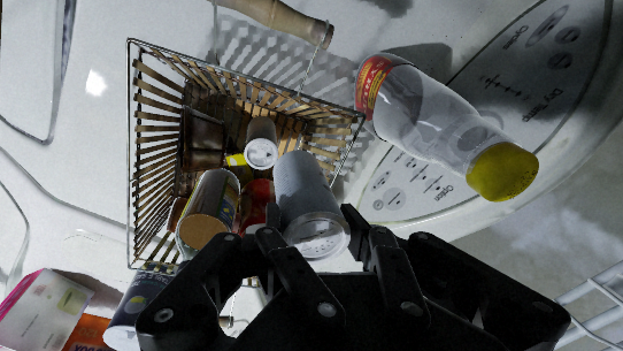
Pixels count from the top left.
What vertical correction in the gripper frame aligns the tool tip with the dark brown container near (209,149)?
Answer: 1.3 cm up
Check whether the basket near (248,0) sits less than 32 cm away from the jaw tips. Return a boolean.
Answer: true
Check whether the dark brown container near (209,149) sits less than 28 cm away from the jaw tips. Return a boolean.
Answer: true
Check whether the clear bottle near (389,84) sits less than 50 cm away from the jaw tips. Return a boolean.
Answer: true
